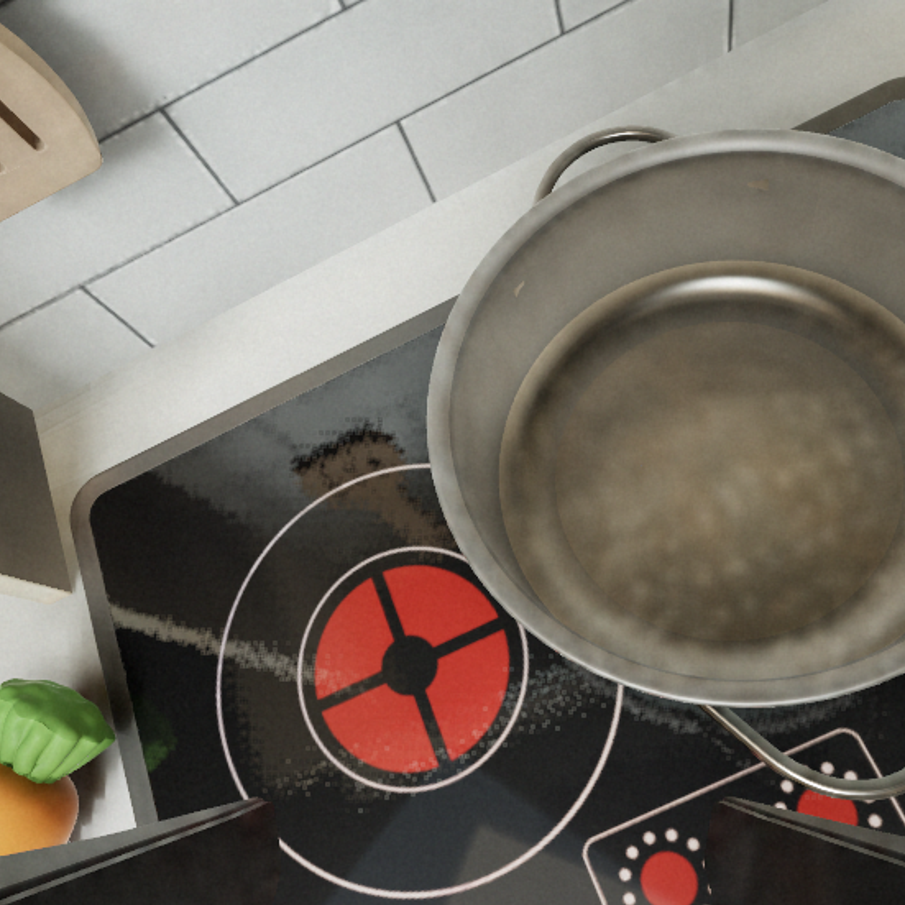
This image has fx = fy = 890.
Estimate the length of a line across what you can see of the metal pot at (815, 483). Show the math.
True span ≈ 12.0 cm
Opposite edges: (625, 686), (891, 154)
Apparent span = √((891 − 625)² + (686 − 154)²) = 595 px
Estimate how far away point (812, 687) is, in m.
0.15
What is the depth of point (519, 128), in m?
0.26
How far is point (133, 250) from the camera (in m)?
0.24
